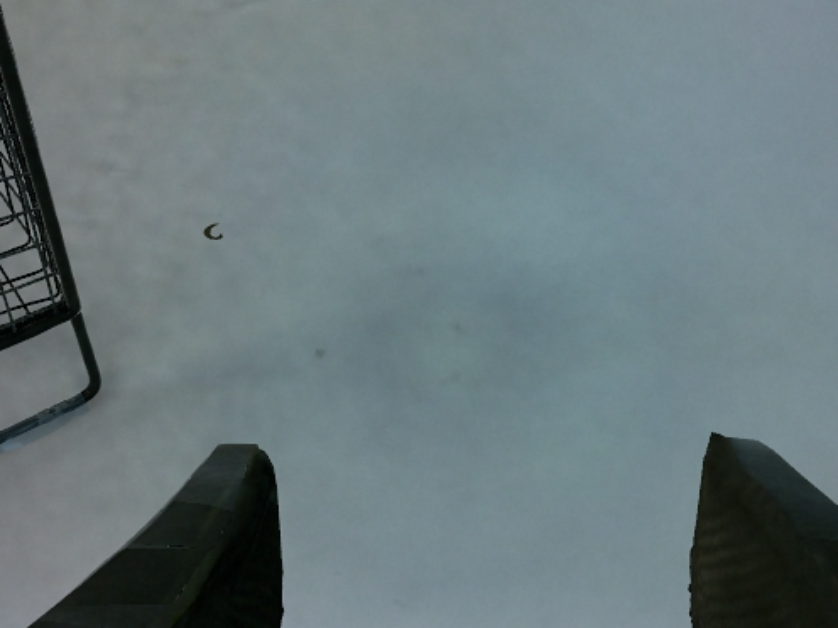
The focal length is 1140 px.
### What is the lateral distance, with direction, from the gripper tips to the black wire rack at (53, 240)? No need to be exact. Reply in plain English.
Measured left/right from the fingertips, the black wire rack at (53, 240) sits 0.11 m left.

### Which way is the spot at (649, 220) from the gripper, left or right? Reply in plain English.
In the photo, the spot at (649, 220) is found to the right of the gripper.

### How far across, left or right, is the spot at (654, 299) from the jaws? No need to be exact. Reply in plain English.
The left/right gap between the gripper fingers and the spot at (654, 299) measures 0.07 m right.

### Along the gripper's axis, how far is the black wire rack at (53, 240) ahead of the jaws? No need to be exact. Reply in plain English.
Along where the gripper points, the separation between its tips and the black wire rack at (53, 240) is 0.19 m.

